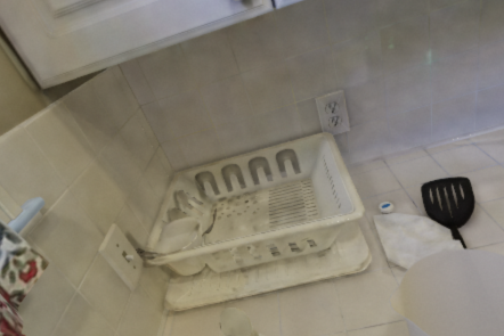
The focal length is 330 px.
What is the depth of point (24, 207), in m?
0.42
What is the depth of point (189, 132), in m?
0.88
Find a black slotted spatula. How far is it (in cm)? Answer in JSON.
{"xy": [431, 210], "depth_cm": 68.4}
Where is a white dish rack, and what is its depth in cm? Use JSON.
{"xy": [282, 201], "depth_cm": 85.0}
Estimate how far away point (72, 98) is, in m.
0.58
